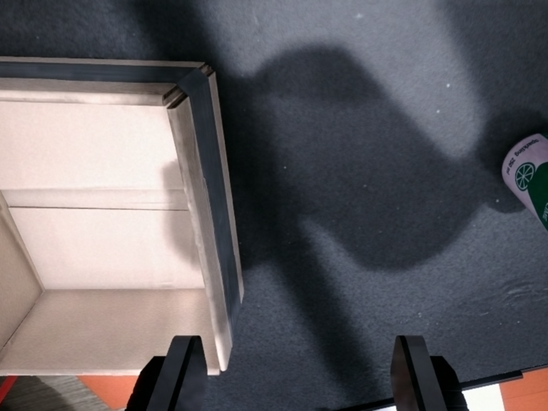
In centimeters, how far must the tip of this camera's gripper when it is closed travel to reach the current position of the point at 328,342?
32.9

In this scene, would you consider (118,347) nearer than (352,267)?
Yes

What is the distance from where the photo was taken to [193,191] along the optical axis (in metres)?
0.233

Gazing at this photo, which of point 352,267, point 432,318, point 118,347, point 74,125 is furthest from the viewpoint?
point 432,318

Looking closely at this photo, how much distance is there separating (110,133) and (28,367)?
193 millimetres

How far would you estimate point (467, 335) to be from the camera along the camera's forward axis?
1.335 ft

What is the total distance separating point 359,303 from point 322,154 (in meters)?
0.167

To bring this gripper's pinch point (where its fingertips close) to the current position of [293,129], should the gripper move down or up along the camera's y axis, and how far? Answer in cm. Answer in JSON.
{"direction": "up", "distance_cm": 10.4}

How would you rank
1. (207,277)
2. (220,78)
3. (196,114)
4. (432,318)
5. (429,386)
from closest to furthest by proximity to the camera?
(429,386)
(196,114)
(207,277)
(220,78)
(432,318)

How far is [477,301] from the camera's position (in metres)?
0.382

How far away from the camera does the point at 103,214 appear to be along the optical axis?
351mm

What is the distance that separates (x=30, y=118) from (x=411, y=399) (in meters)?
0.320

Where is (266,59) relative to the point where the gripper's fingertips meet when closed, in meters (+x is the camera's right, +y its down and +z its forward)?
(-0.012, -0.148, 0.164)

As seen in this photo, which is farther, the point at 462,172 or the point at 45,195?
the point at 45,195

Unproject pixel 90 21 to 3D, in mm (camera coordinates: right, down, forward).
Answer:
(-122, -124, 279)

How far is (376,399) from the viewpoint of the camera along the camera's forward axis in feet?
1.554

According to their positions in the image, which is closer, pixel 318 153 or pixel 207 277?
pixel 207 277

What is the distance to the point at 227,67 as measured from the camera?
11.27 inches

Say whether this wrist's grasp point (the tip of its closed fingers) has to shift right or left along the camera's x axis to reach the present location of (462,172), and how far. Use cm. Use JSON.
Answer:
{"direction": "right", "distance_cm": 14.6}

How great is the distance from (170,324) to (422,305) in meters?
0.242

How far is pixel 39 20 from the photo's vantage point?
282 mm

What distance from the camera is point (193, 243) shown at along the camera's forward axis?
363mm

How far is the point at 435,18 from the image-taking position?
0.257m

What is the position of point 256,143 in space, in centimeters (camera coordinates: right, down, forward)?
(-1.3, -4.8, 31.5)

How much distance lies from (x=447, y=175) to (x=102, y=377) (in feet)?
5.603

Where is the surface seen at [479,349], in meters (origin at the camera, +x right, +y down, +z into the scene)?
(0.223, 0.156, 0.417)
